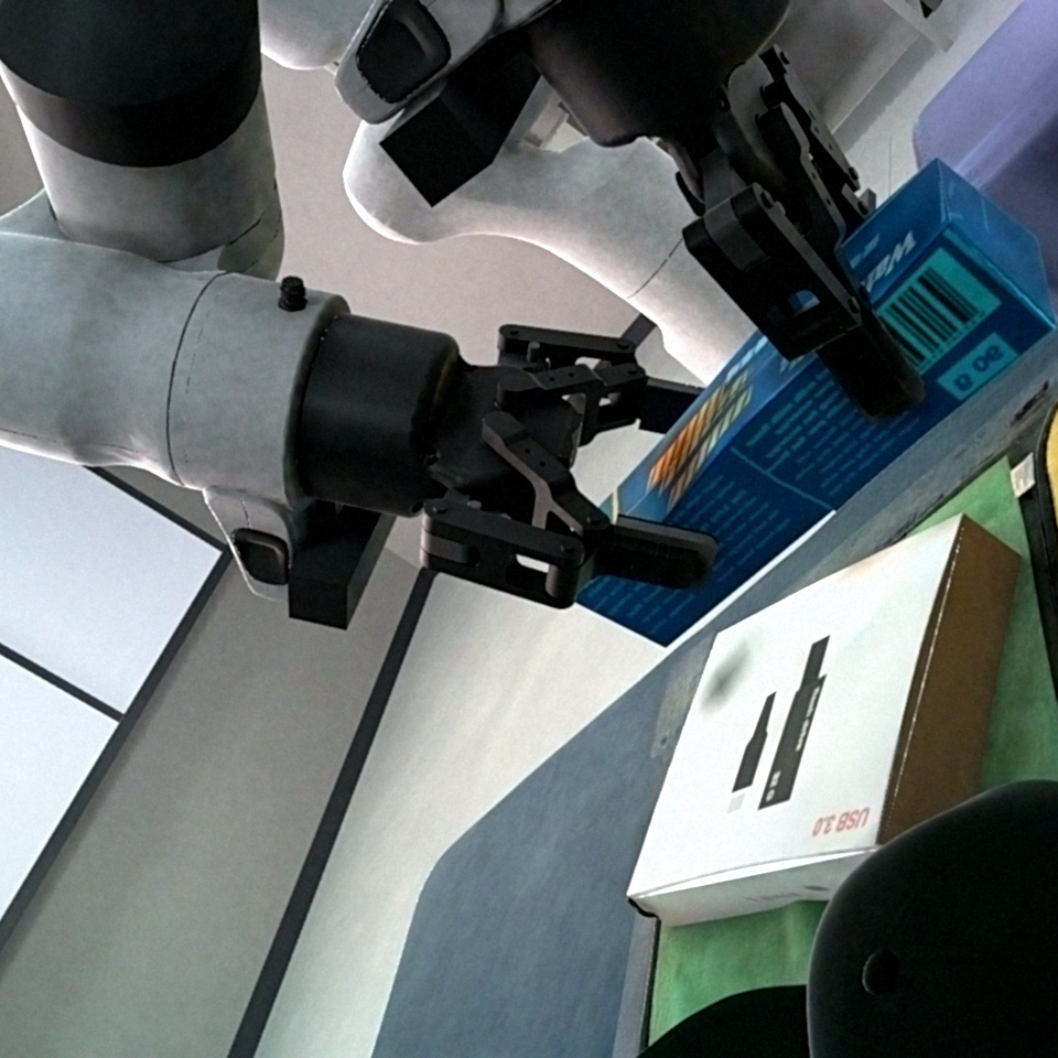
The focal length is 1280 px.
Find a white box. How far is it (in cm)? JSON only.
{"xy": [798, 756], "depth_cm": 60.2}
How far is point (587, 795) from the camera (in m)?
0.902
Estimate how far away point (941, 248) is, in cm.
39.3
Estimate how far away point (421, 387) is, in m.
0.475
